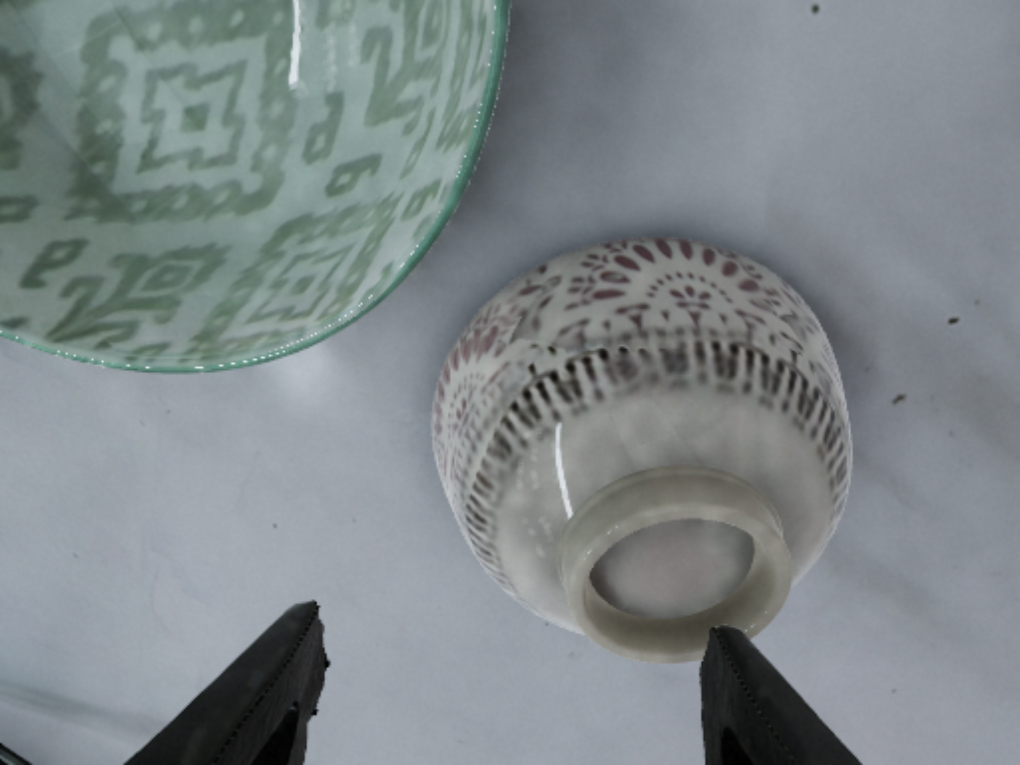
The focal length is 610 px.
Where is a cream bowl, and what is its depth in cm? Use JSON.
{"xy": [614, 512], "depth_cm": 12.1}
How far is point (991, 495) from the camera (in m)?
0.191
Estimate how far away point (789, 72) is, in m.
0.134
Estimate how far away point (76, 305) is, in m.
0.107
